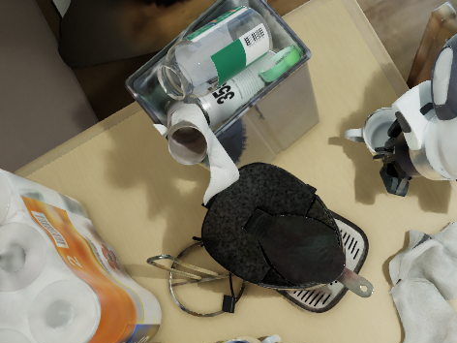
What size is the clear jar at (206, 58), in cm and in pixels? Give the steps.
True span: about 16.6 cm
Edge pixels: (162, 88), (264, 20)
Span in pixels = sqrt((264 - 162)^2 + (88 - 20)^2) = 123 px
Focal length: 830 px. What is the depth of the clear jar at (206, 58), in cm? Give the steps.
Distance = focal length * true span / span in pixels = 830 * 16.6 / 123 = 112.0 cm
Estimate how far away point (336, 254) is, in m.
1.11
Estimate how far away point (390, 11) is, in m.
2.27
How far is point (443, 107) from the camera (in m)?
1.00
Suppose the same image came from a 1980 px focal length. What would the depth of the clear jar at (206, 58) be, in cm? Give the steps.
Distance = focal length * true span / span in pixels = 1980 * 16.6 / 123 = 267.2 cm
